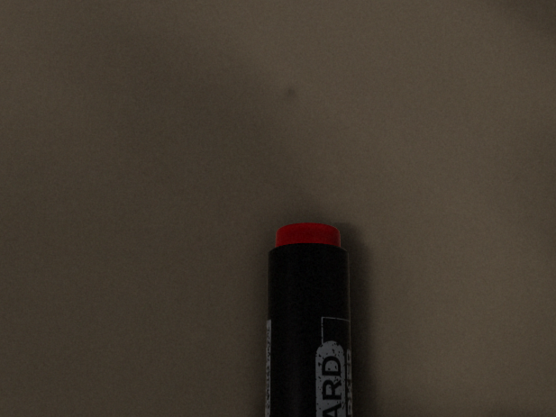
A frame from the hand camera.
depth of the black marker @ column 298, row 308	12.1 cm
sensor-to-spot at column 458, row 48 distance	16.0 cm
depth at the spot at column 208, row 267	14.4 cm
